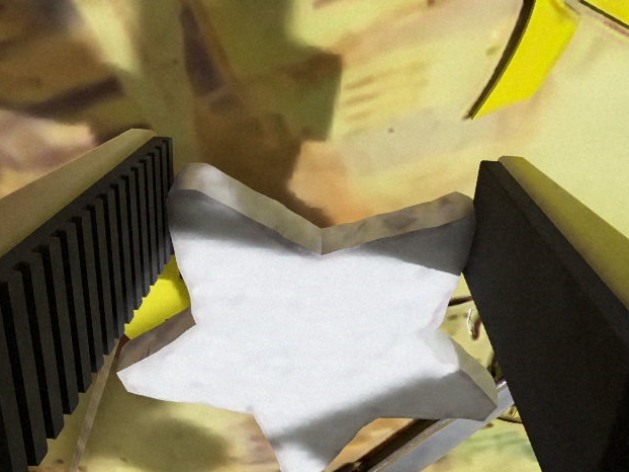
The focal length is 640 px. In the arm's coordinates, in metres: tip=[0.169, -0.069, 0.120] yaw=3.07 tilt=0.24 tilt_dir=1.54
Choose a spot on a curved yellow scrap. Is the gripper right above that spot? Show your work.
Curved yellow scrap: at (511, 85)
Spot straight below the gripper: (331, 77)
Error right in the picture ≈ 0.043 m
Error up in the picture ≈ 0.002 m
Picture right, in the arm's axes = (cos(yaw), sin(yaw)) = (cos(3.07), sin(3.07)) = (-0.997, 0.072)
Picture up, in the arm's axes = (-sin(yaw), cos(yaw)) = (-0.072, -0.997)
Move = error right × picture right + error up × picture up = 0.043 × (-0.997, 0.072) + 0.002 × (-0.072, -0.997) = (-0.043, 0.001) m
Target = tip + move = (0.169, -0.069) + (-0.043, 0.001) = (0.126, -0.068) m
Length of the move = √((-0.043)² + 0.001²) = 0.043 m
Lined up (within 0.02 m)? 0.043 ≥ 0.02, so no
